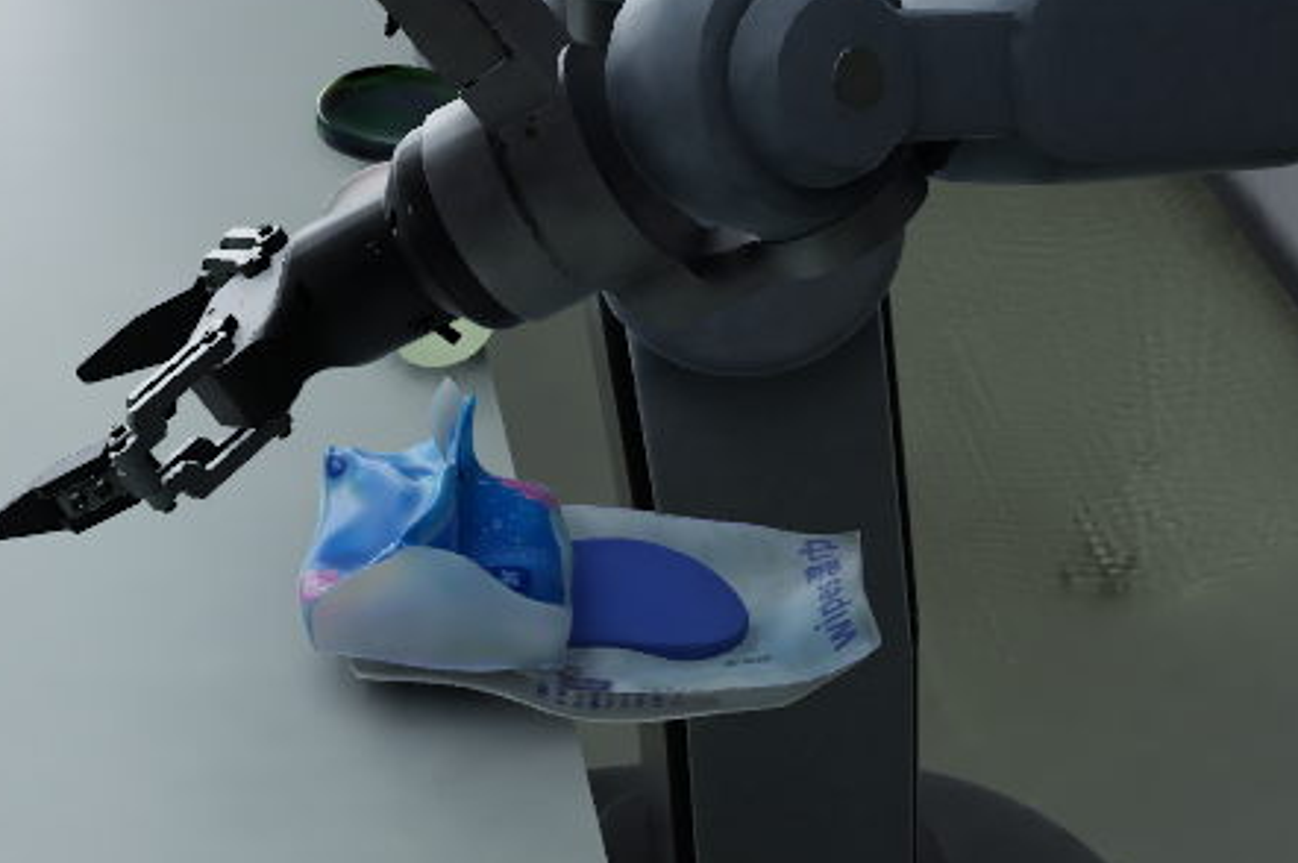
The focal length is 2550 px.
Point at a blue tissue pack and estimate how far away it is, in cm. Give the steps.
Position in the image: (380, 541)
Opposite edges: (317, 523), (566, 523)
Size in the image = 566 - 317 = 249 px
Real size ≈ 10.4 cm
Distance = focal length * real size / size in the image = 2550 * 10.4 / 249 = 106.5 cm
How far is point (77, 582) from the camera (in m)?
1.059
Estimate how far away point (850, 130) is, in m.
0.767
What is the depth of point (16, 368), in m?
1.190
